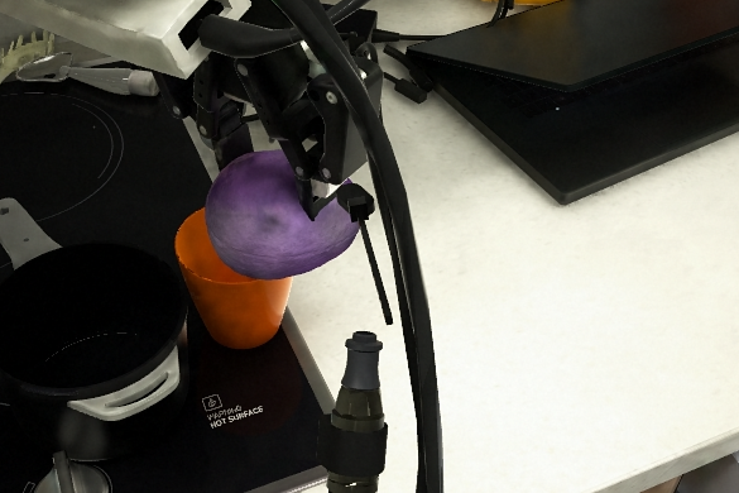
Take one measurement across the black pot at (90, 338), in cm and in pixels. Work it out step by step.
Real size ≈ 13.2 cm
Edge pixels: (83, 242), (83, 461)
Size in pixels = 461 - 242 = 219 px
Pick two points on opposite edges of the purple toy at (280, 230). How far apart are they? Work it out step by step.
Real size ≈ 7.2 cm
Edge pixels: (217, 175), (320, 266)
Size in pixels = √((320 - 217)² + (266 - 175)²) = 137 px
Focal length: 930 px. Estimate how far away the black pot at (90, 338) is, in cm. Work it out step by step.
Depth = focal length × real size / size in pixels = 930 × 13.2 / 219 = 56.1 cm
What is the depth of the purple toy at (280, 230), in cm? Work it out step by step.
Depth = focal length × real size / size in pixels = 930 × 7.2 / 137 = 48.9 cm
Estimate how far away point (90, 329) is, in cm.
62.0
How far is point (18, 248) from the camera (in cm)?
58.0
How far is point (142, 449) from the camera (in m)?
0.56
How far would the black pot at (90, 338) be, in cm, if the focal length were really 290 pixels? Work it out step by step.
Depth = focal length × real size / size in pixels = 290 × 13.2 / 219 = 17.5 cm
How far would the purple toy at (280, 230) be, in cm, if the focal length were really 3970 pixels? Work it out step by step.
Depth = focal length × real size / size in pixels = 3970 × 7.2 / 137 = 208.6 cm
